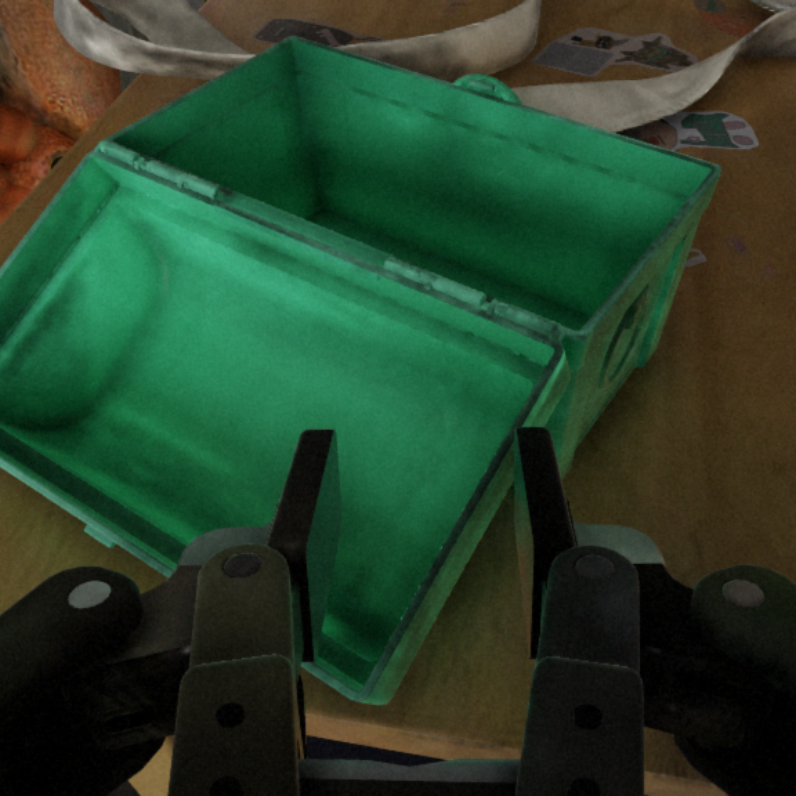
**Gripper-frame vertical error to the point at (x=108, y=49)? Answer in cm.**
up by 5.3 cm

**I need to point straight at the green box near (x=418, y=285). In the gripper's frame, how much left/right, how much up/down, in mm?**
left by 2 mm; up by 25 mm

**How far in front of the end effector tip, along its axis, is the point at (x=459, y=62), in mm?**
~247 mm

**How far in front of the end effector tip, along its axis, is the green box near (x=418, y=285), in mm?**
~33 mm

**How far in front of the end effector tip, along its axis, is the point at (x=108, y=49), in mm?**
~228 mm

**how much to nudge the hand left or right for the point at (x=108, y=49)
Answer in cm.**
left by 13.0 cm

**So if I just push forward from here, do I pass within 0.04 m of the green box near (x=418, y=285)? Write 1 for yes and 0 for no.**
1

